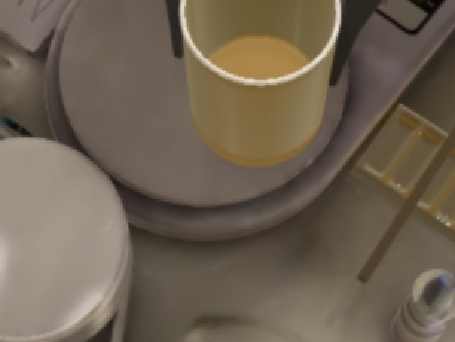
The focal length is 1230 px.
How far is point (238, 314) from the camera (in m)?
0.633
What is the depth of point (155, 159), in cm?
61.8
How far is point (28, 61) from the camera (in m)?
0.674
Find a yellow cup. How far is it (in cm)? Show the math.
Location: (271, 101)
Edges: (184, 54), (332, 54)
Span in the image = 332 - 184 = 148 px
Real span ≈ 6.3 cm
Distance = focal length · real span / span in the image = 1230 · 6.3 / 148 = 52.4 cm
